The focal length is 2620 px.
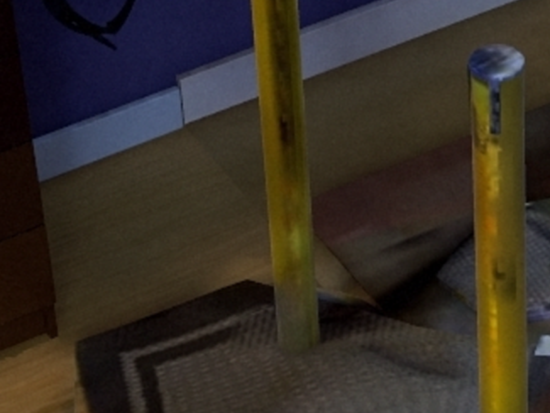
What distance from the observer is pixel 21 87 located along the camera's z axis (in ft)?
13.332

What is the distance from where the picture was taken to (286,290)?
419.2 cm

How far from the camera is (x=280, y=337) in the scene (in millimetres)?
4283

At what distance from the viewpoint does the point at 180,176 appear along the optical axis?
4.736 m

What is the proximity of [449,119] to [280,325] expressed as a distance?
28.74 inches

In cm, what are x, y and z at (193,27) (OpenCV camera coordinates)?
(-14.7, -32.4, 474.7)

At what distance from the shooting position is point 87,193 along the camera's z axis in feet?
15.466

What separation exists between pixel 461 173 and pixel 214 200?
44.4 centimetres

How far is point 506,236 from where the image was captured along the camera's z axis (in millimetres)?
3445

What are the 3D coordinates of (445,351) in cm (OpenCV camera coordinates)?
(27.9, 23.6, 427.9)

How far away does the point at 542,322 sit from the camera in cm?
438.5

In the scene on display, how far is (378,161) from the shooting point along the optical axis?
4.738m

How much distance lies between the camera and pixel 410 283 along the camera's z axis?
4.476 m

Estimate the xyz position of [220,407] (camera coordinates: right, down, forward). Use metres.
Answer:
(-0.087, 0.324, 4.225)
